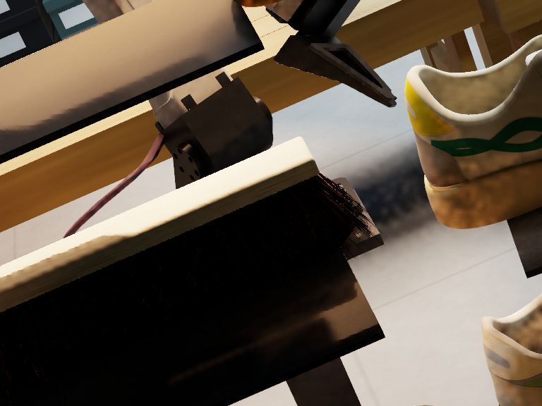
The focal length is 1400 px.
[request] Looking at this photo, what's the depth of the brush @ (288, 235) (metres)? Digits only.
[reply] 0.76
[request] please estimate depth for the point at (459, 299)
Give it in metres. Digits only.
[reply] 2.30
[request] When you look at this photo, can you tell me which of the two, the point at (470, 399) or the point at (20, 61), is positioned farther away from the camera that took it?
[reply] point at (470, 399)
[request] the depth at the point at (262, 28) (metres)? Digits only.
[reply] 2.48
